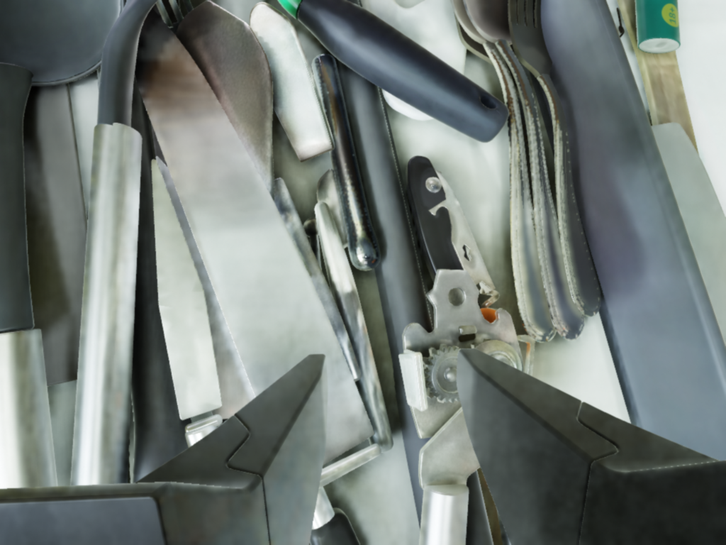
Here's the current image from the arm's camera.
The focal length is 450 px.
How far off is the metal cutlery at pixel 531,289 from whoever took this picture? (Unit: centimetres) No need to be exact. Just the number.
20
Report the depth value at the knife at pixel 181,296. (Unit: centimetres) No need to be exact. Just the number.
17
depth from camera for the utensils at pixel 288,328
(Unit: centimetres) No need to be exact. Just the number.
18
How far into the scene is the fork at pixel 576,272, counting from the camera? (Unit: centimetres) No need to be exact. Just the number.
21
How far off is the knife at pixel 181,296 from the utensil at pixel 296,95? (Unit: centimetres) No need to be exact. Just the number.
10
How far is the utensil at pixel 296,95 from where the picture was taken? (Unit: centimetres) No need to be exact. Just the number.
19
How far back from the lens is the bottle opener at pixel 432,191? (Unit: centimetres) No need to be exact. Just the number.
20
